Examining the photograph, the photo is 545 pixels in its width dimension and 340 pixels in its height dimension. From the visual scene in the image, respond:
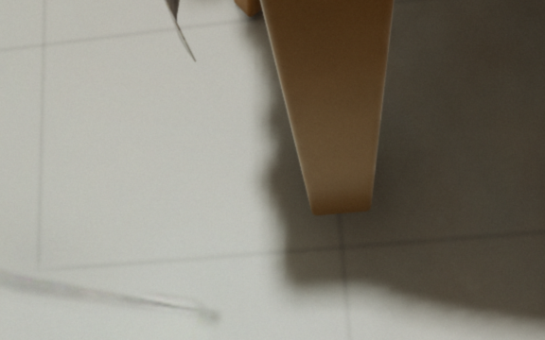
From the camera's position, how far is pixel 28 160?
100.8 cm

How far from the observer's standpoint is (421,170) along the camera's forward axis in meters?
0.960

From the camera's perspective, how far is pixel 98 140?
1006 mm

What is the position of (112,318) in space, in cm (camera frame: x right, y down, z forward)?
(-18.8, 17.5, 95.1)

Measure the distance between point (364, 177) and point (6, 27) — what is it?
0.554 metres

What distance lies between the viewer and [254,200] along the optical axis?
96.9cm

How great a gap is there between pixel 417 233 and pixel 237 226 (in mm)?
206

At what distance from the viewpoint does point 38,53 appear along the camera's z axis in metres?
1.043

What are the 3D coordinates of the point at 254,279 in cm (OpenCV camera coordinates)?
(-2.1, 12.6, 94.7)

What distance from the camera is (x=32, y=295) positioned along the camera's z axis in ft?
3.169

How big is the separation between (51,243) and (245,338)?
263 mm

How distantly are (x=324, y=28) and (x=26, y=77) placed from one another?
0.689 meters

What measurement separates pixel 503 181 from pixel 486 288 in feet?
0.401

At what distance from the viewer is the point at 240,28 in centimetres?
102.4

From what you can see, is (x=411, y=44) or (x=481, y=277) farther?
(x=411, y=44)

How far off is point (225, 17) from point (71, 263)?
1.187 ft

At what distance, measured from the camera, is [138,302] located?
3.125 ft

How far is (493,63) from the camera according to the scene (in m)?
0.983

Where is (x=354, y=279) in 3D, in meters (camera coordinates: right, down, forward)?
(0.091, 0.123, 0.937)
